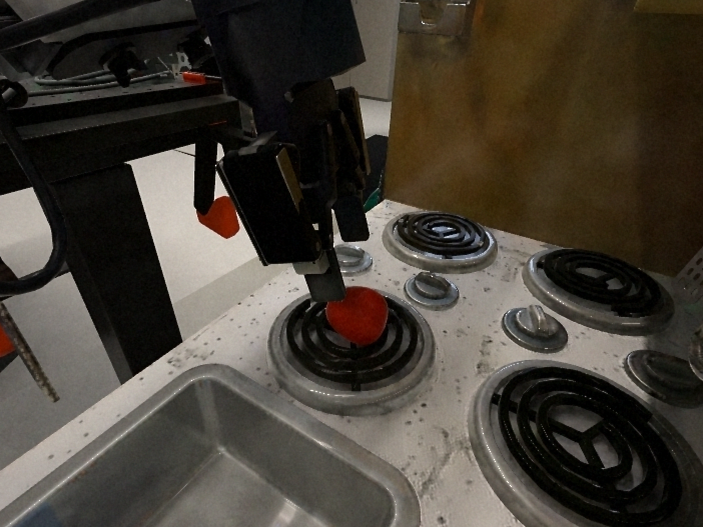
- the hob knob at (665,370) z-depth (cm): 28.5
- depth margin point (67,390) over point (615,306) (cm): 58.7
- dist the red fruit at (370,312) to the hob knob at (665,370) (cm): 22.7
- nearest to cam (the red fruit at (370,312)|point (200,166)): red fruit at (370,312)
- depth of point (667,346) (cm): 32.4
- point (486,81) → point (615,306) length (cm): 26.9
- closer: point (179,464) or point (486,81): point (179,464)
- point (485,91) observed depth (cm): 43.0
